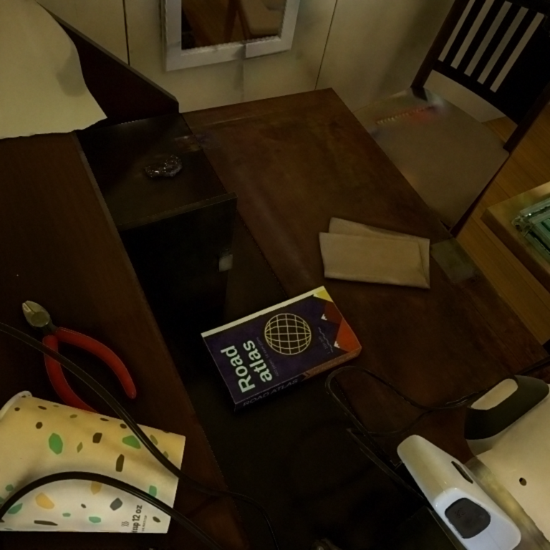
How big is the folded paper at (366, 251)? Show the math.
Physical span ≈ 18.3 cm
Opposite edges: (320, 246), (428, 258)
Apparent span = √((428 - 320)² + (258 - 246)²) = 109 px
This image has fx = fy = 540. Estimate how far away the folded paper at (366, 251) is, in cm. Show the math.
Depth = focal length · physical span / apparent span = 540 · 18.3 / 109 = 90.7 cm
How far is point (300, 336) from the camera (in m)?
0.731
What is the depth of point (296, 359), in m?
0.710
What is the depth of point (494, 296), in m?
0.869
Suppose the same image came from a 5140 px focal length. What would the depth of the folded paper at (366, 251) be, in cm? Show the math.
Depth = focal length · physical span / apparent span = 5140 · 18.3 / 109 = 863.0 cm
